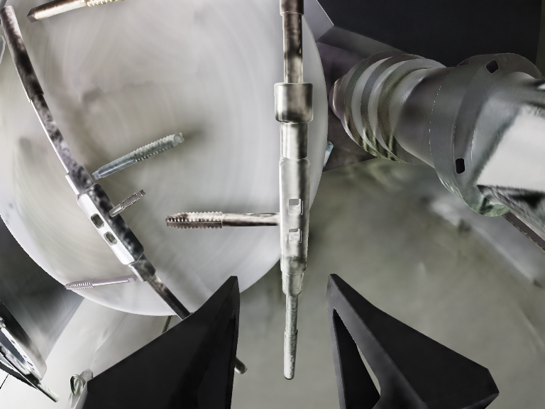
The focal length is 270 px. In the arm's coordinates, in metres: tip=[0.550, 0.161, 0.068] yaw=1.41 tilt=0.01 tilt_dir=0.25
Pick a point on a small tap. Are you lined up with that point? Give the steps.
Small tap: at (163, 147)
Spot straight below the gripper: (282, 266)
Error right in the image ≈ -0.048 m
Error up in the image ≈ 0.056 m
Image right, in the arm's axes = (cos(yaw), sin(yaw)) = (cos(1.41), sin(1.41)) = (0.160, 0.987)
Image up, in the arm's axes = (-sin(yaw), cos(yaw)) = (-0.987, 0.160)
Move = error right × image right + error up × image up = -0.048 × (0.160, 0.987) + 0.056 × (-0.987, 0.160) = (-0.063, -0.038) m
Goal = tip + move = (0.550, 0.161) + (-0.063, -0.038) = (0.487, 0.123) m
Distance to move = √((-0.063)² + (-0.038)²) = 0.074 m
Lined up (within 0.02 m)? 0.074 ≥ 0.02, so no
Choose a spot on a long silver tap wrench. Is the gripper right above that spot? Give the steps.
Long silver tap wrench: at (296, 187)
Spot straight below the gripper: (282, 266)
Error right in the image ≈ 0.006 m
Error up in the image ≈ 0.039 m
Image right, in the arm's axes = (cos(yaw), sin(yaw)) = (cos(1.41), sin(1.41)) = (0.160, 0.987)
Image up, in the arm's axes = (-sin(yaw), cos(yaw)) = (-0.987, 0.160)
Move = error right × image right + error up × image up = 0.006 × (0.160, 0.987) + 0.039 × (-0.987, 0.160) = (-0.038, 0.012) m
Goal = tip + move = (0.550, 0.161) + (-0.038, 0.012) = (0.512, 0.173) m
Distance to move = √((-0.038)² + 0.012²) = 0.040 m
Lined up (within 0.02 m)? 0.040 ≥ 0.02, so no
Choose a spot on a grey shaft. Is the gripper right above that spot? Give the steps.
Grey shaft: at (500, 150)
Spot straight below the gripper: (282, 266)
Error right in the image ≈ 0.137 m
Error up in the image ≈ 0.053 m
Image right, in the arm's axes = (cos(yaw), sin(yaw)) = (cos(1.41), sin(1.41)) = (0.160, 0.987)
Image up, in the arm's axes = (-sin(yaw), cos(yaw)) = (-0.987, 0.160)
Move = error right × image right + error up × image up = 0.137 × (0.160, 0.987) + 0.053 × (-0.987, 0.160) = (-0.030, 0.144) m
Goal = tip + move = (0.550, 0.161) + (-0.030, 0.144) = (0.520, 0.305) m
Distance to move = √((-0.030)² + 0.144²) = 0.147 m
Lined up (within 0.02 m)? 0.147 ≥ 0.02, so no
